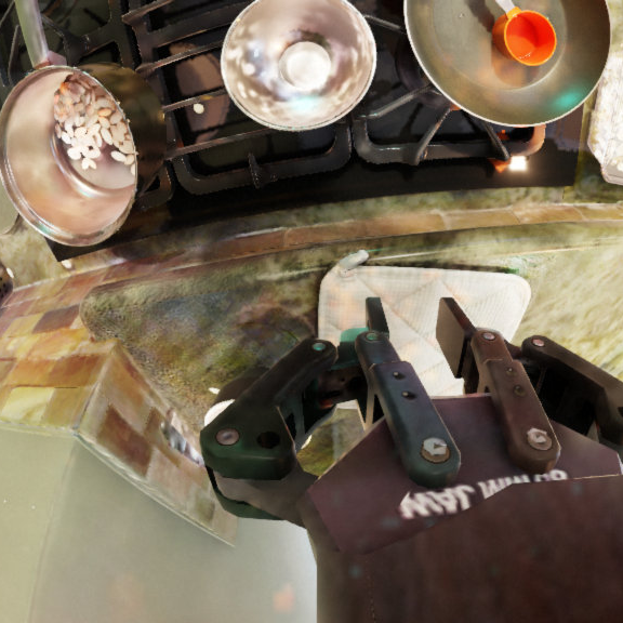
If you want to line up with the shiny metal bowl at [305, 64], is it a left or a right move? Left
If you want to line up with the pot at [38, 172], is it a left or a right move? Left
If you want to line up with the orange cup, is it a left or a right move? Right
If you want to line up with the grate at [147, 69], is it a left or a right move? Left
If you want to line up with the point at [451, 78], is it a left or a right move? Right
If you want to line up with the point at [48, 424], is it a left or a right move? Left
